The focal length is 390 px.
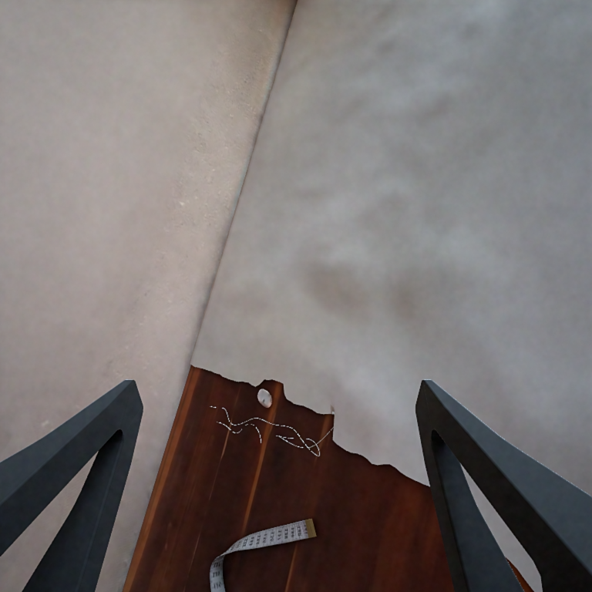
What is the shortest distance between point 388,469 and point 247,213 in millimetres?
440

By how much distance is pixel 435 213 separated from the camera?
0.42 metres

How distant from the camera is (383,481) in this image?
37.4cm

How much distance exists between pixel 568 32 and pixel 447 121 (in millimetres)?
133

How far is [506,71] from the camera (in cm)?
42.6

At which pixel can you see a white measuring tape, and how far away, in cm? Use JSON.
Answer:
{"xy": [304, 526], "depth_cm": 40.7}

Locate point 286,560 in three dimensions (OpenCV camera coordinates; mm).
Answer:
(-10, 282, 410)

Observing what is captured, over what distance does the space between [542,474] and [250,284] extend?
0.52 m

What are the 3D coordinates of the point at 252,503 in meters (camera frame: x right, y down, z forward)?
(-0.052, 0.247, 0.460)

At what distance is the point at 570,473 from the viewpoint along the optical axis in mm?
286

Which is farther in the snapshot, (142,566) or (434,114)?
(142,566)

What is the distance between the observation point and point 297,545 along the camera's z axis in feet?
1.34

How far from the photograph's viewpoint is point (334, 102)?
59.0 cm

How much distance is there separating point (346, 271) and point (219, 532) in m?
0.36

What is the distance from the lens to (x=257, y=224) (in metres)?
0.62

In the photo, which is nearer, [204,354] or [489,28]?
[489,28]

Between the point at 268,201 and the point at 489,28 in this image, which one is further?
the point at 268,201

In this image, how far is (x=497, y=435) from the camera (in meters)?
0.09
